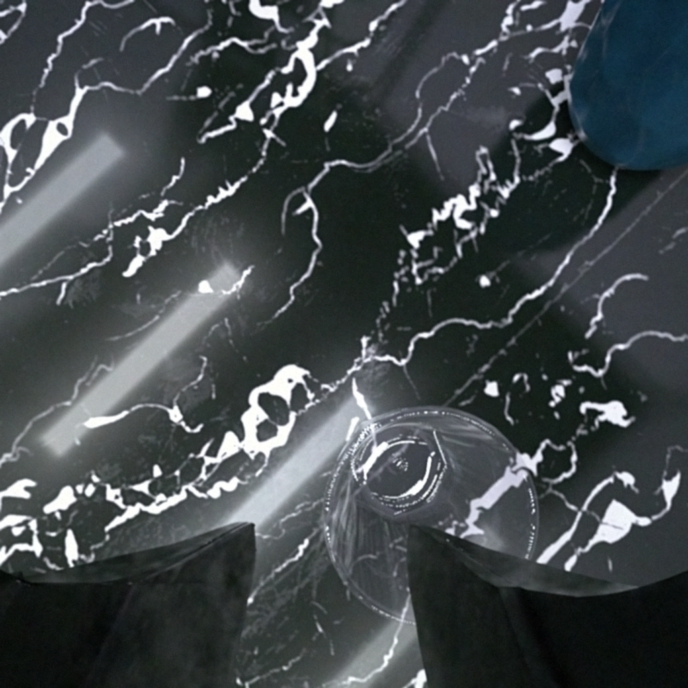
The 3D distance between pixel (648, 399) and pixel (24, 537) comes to 0.284 meters.
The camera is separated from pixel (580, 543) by 0.202 meters.
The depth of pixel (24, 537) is 0.196 meters.
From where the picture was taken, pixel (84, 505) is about 0.198 meters away.
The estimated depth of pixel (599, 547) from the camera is 0.202 meters.
